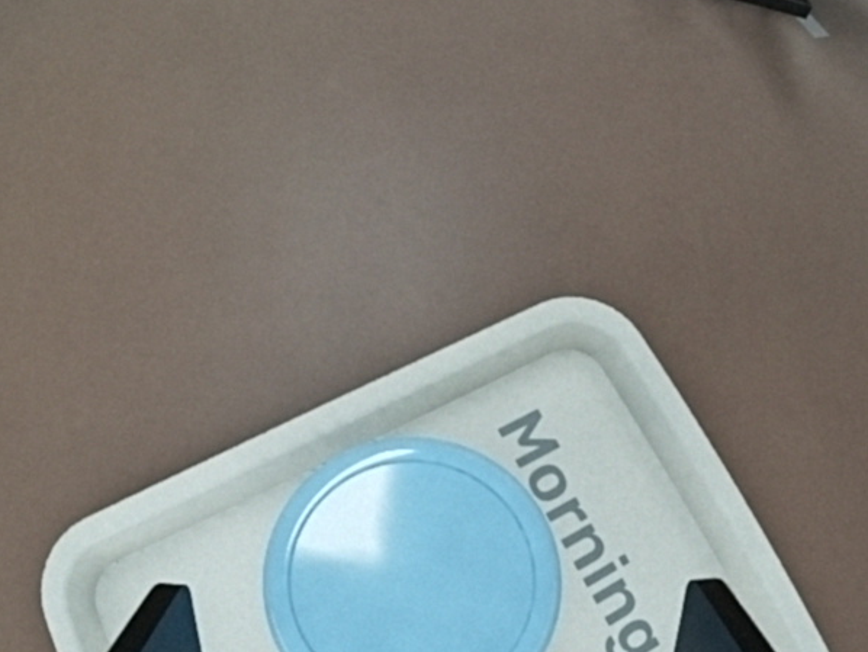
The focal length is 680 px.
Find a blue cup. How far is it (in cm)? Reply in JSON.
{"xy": [395, 548], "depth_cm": 12.5}
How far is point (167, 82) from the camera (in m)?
0.283
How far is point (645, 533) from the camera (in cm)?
20.6
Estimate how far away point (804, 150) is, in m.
0.276
